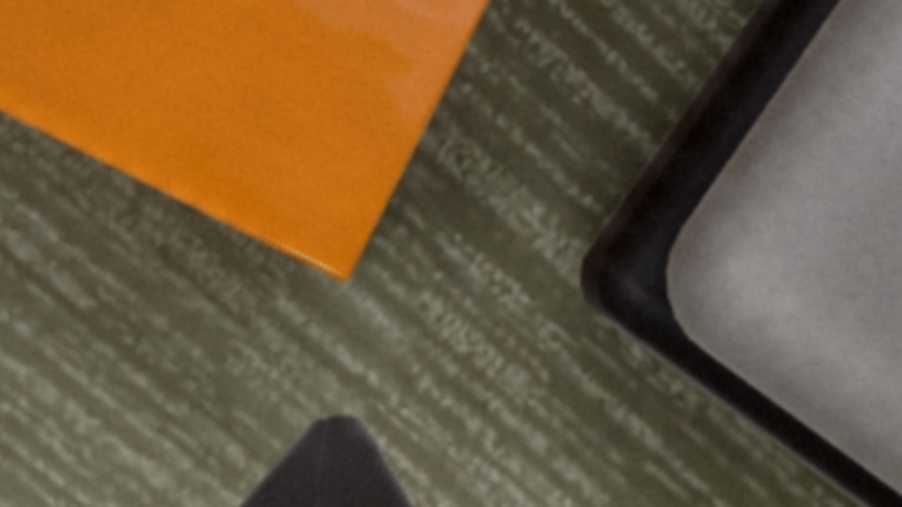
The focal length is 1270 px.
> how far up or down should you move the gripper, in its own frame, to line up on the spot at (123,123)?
down by 122 millimeters
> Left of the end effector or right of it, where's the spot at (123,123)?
left
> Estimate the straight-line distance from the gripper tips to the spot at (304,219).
approx 403 millimeters
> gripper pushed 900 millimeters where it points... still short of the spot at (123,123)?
no
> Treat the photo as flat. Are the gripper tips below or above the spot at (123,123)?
below
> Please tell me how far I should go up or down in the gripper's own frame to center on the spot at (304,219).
down by 161 millimeters
